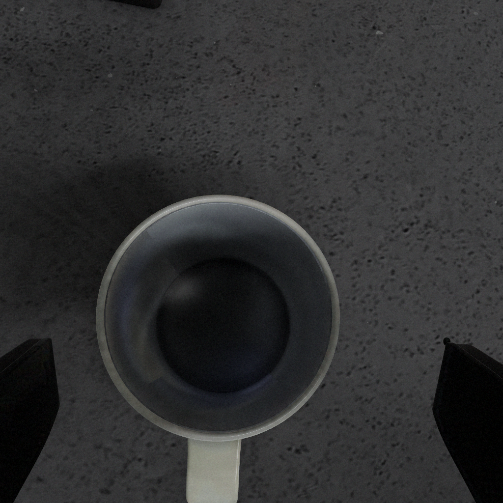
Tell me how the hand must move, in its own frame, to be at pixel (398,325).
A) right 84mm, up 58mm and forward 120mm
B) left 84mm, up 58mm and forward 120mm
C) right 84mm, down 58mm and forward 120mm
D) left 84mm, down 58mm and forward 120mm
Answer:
C) right 84mm, down 58mm and forward 120mm
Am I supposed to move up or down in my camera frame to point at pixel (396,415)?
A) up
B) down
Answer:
B) down
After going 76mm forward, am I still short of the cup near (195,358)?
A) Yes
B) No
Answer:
A) Yes
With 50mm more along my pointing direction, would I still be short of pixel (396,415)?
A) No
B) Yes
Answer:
B) Yes
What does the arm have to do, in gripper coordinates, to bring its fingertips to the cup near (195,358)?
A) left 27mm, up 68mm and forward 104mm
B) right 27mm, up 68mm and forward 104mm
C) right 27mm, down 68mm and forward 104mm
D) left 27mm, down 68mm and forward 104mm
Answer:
D) left 27mm, down 68mm and forward 104mm
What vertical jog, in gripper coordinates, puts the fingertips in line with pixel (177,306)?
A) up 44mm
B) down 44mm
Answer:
B) down 44mm
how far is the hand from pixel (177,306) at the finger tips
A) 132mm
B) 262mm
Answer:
A) 132mm
